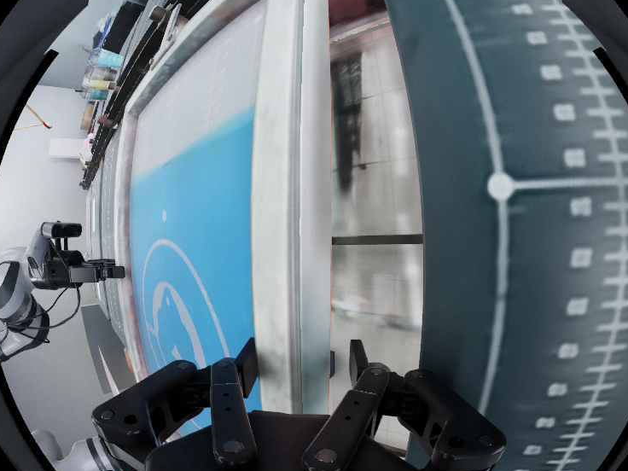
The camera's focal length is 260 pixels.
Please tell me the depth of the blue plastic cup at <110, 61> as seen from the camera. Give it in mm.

705 mm

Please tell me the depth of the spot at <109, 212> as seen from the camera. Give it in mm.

558 mm

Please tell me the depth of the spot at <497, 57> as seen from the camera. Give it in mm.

79 mm

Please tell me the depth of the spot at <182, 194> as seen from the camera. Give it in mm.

240 mm

